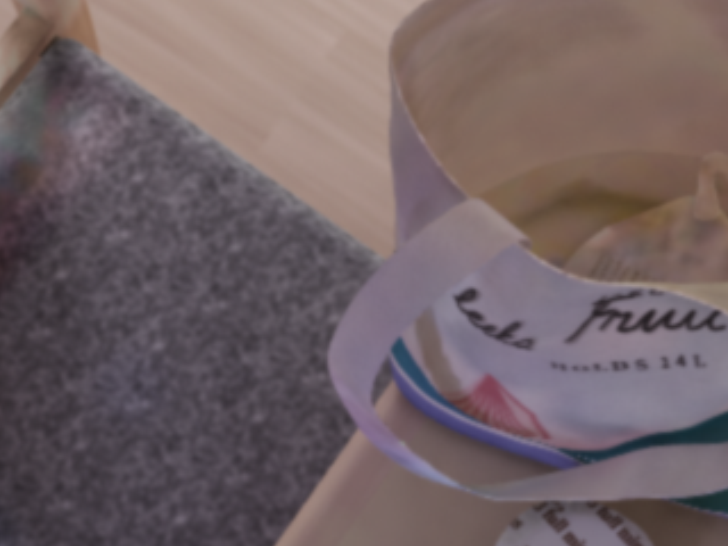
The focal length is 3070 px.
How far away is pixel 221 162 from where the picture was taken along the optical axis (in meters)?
2.072

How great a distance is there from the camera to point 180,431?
2.026 meters

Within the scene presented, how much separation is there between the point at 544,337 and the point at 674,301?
0.063m

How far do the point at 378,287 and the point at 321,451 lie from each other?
0.621 metres

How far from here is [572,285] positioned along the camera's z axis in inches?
54.72

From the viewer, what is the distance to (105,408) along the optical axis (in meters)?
2.032

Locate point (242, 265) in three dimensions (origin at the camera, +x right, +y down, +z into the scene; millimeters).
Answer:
(-81, -5, 2053)

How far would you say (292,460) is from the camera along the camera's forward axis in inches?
79.43

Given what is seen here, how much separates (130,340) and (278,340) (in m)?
0.098

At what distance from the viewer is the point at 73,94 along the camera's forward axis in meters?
2.089

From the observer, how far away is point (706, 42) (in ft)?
5.063

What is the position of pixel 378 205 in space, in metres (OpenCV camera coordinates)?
(0.012, -0.055, 2.531)

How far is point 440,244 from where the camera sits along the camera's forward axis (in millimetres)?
1369

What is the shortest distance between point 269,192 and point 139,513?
0.232m

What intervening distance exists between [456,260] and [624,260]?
0.304 metres

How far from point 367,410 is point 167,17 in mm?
1143

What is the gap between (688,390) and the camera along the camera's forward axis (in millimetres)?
1484

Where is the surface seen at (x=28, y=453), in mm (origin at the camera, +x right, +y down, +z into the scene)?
(-219, 118, 2027)
